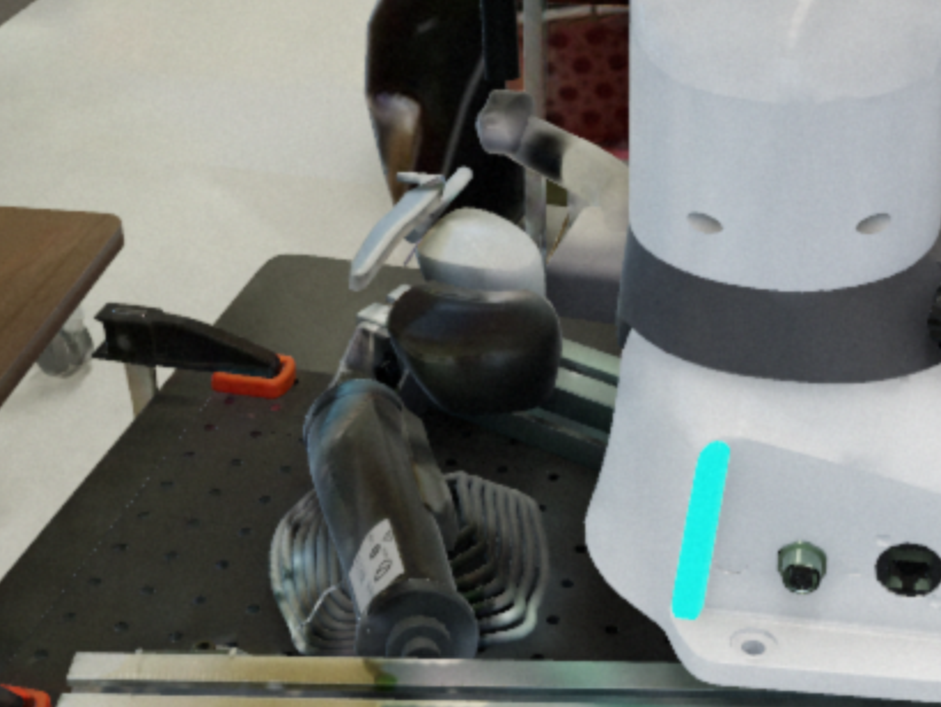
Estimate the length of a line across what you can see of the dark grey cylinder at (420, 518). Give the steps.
Actual size ≈ 11.7 cm
Edge pixels: (285, 518), (541, 518)
Size in pixels = 541 − 285 = 256 px
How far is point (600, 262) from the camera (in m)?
1.022
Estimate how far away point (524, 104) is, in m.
1.187
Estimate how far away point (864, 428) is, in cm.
63.7
